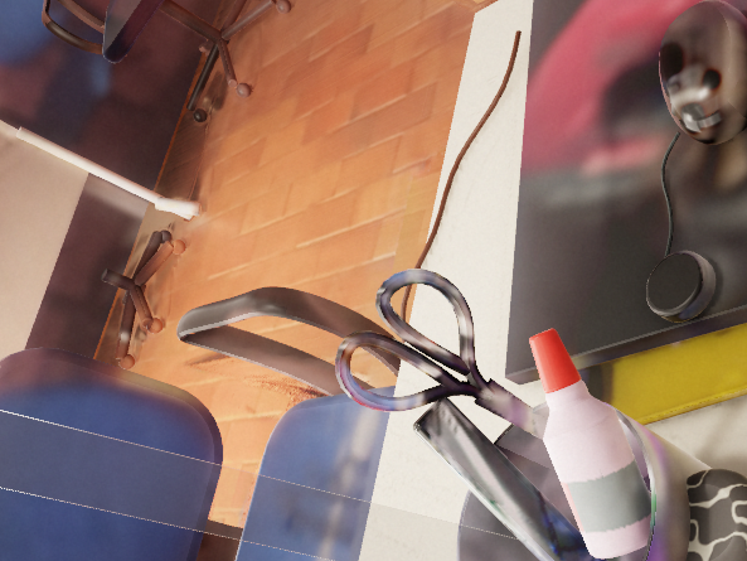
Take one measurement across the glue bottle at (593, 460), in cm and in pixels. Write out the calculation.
Real size ≈ 7.1 cm
Opposite edges: (564, 388), (631, 551)
Size in pixels = √((631 − 564)² + (551 − 388)²) = 176 px
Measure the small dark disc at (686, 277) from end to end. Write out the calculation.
Real size ≈ 3.7 cm
Opposite edges: (661, 316), (701, 256)
Size in pixels = √((701 − 661)² + (316 − 256)²) = 72 px
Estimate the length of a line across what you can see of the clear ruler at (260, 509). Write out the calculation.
Real size ≈ 2.8 cm
Opposite edges: (252, 543), (269, 476)
Size in pixels = √((269 − 252)² + (543 − 476)²) = 69 px
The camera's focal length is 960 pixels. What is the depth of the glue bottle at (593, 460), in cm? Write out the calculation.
Depth = focal length × real size / size in pixels = 960 × 7.1 / 176 = 38.7 cm
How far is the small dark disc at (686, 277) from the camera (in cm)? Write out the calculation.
Depth = focal length × real size / size in pixels = 960 × 3.7 / 72 = 49.3 cm
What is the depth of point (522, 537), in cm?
45.0
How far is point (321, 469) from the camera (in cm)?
129.6
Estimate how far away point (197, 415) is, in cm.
143.6
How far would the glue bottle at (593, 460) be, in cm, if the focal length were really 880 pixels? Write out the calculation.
Depth = focal length × real size / size in pixels = 880 × 7.1 / 176 = 35.5 cm
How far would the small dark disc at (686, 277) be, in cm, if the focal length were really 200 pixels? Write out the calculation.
Depth = focal length × real size / size in pixels = 200 × 3.7 / 72 = 10.3 cm
